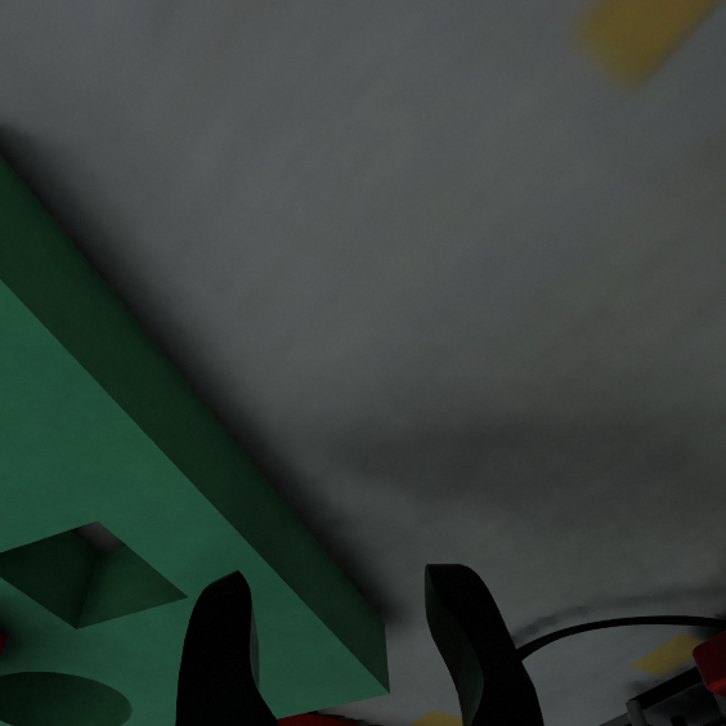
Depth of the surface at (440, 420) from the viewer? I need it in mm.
148 mm
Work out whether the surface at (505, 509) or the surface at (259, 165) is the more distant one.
the surface at (505, 509)
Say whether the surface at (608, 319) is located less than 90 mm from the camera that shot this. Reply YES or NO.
NO
